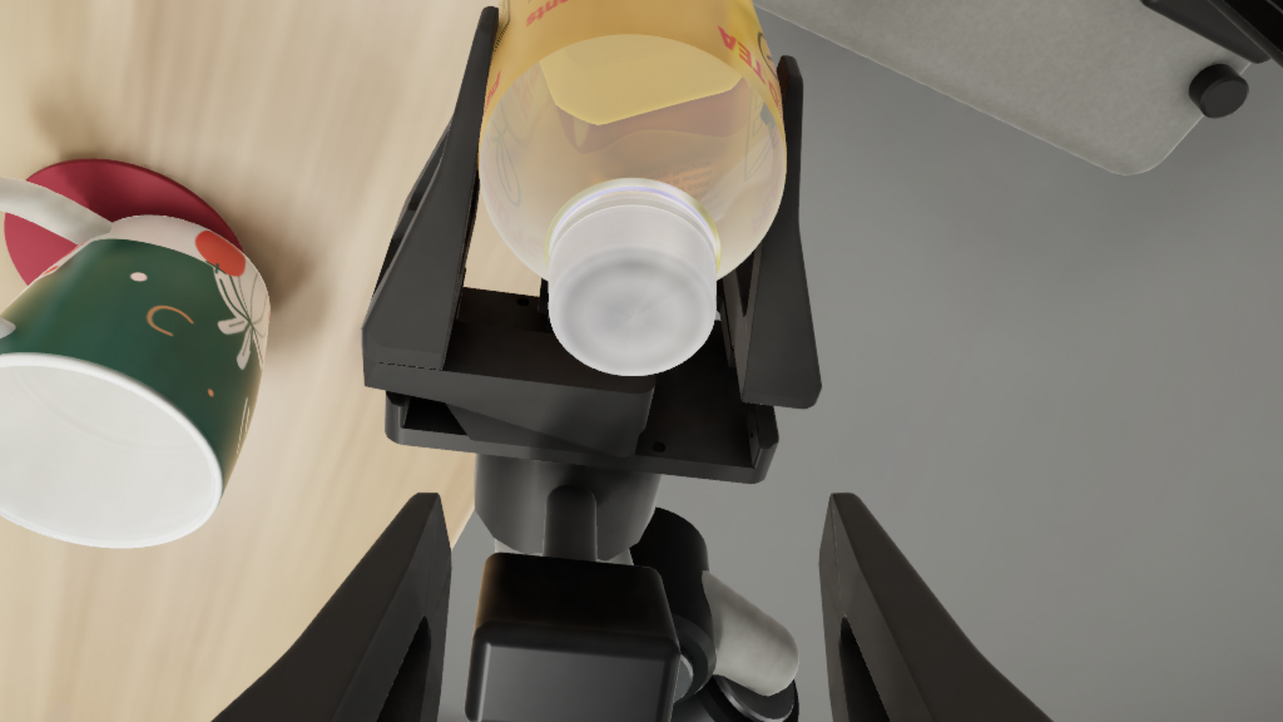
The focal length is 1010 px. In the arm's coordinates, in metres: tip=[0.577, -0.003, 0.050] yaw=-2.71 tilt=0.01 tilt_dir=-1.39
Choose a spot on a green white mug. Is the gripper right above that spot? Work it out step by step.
Green white mug: at (109, 335)
Going straight down, the gripper lands at: (635, 293)
Gap right in the picture ≈ -0.158 m
Gap up in the picture ≈ -0.092 m
Picture right, in the arm's axes = (cos(yaw), sin(yaw)) = (cos(-2.71), sin(-2.71)) = (-0.908, -0.418)
Picture up, in the arm's axes = (-sin(yaw), cos(yaw)) = (0.418, -0.908)
Move = gap right × picture right + gap up × picture up = -0.158 × (-0.908, -0.418) + (-0.092) × (0.418, -0.908) = (0.105, 0.150) m
Target = tip + move = (0.577, -0.003) + (0.105, 0.150) = (0.682, 0.147) m
Length of the move = √(0.105² + 0.150²) = 0.183 m
Lined up (within 0.02 m)? 0.183 ≥ 0.02, so no
